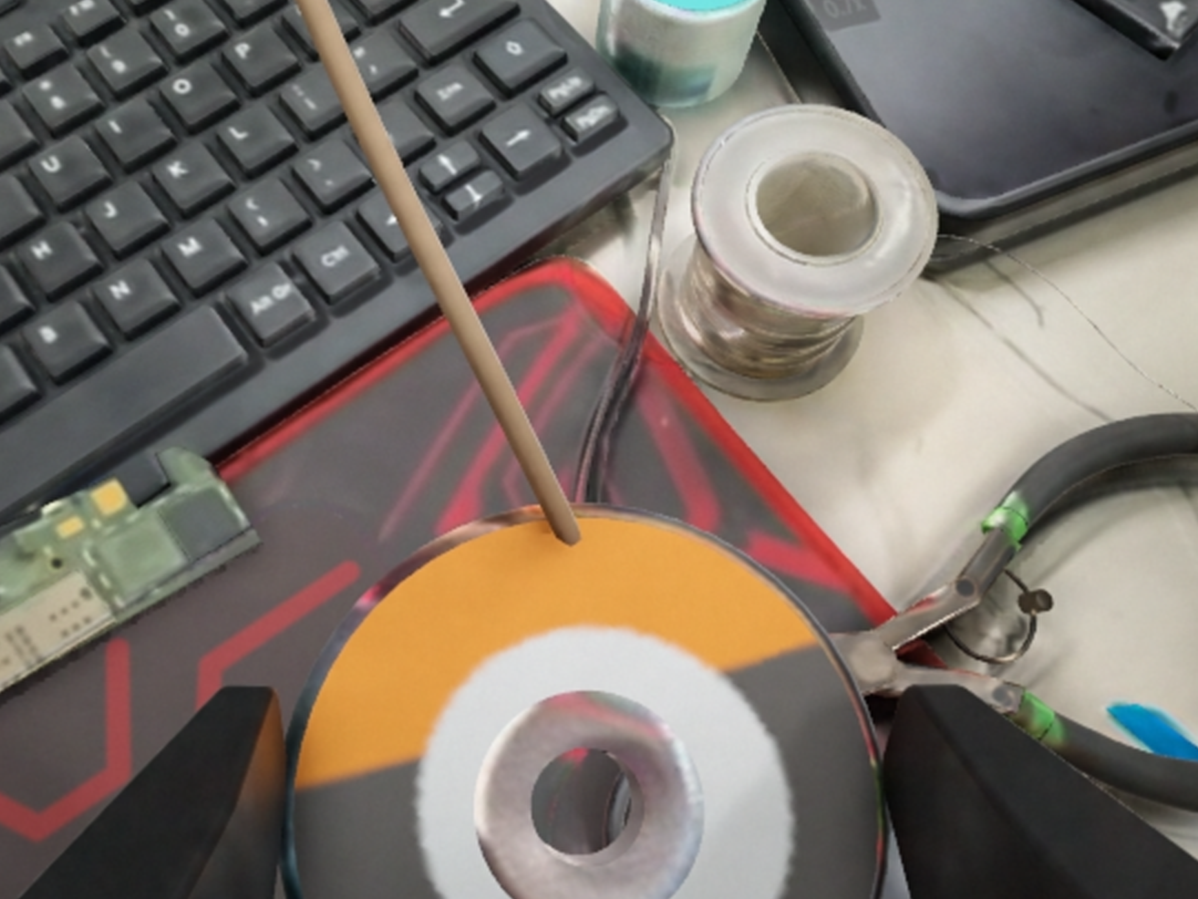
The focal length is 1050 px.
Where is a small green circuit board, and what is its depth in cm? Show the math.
Position in the image: (118, 572)
Endpoints: (55, 503), (117, 624)
Span in the image = sqrt((117 - 55)^2 + (624 - 503)^2) = 136 px
Real span ≈ 2.9 cm
Distance = focal length * real span / span in the image = 1050 * 2.9 / 136 = 22.4 cm
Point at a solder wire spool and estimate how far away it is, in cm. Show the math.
Position in the image: (809, 204)
Endpoints: (687, 369), (880, 126)
Span in the image = sqrt((880 - 687)^2 + (369 - 126)^2) = 310 px
Real span ≈ 6.5 cm
Distance = focal length * real span / span in the image = 1050 * 6.5 / 310 = 22.0 cm
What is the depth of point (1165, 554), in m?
0.233
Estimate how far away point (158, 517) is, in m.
0.223
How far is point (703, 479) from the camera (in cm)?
23.2
